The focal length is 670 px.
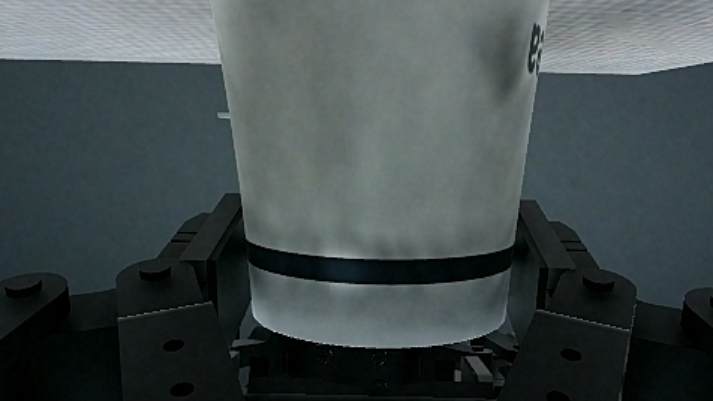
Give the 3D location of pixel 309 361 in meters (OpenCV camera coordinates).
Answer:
(-0.019, 0.066, 0.292)

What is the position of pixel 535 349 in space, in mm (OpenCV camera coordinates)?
(22, 18, 84)

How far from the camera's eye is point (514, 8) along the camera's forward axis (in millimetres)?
110

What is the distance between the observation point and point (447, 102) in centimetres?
10.8

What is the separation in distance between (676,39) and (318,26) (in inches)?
12.73

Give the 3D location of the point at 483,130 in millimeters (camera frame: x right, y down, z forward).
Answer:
(22, -12, 114)

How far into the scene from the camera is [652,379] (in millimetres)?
105

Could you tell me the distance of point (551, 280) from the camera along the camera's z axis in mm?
118

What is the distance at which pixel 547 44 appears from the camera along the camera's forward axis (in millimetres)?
392

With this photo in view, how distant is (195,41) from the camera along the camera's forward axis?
0.418 meters

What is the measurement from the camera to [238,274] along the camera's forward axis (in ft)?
0.454

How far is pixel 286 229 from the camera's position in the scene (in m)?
0.120

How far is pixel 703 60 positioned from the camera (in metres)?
0.454
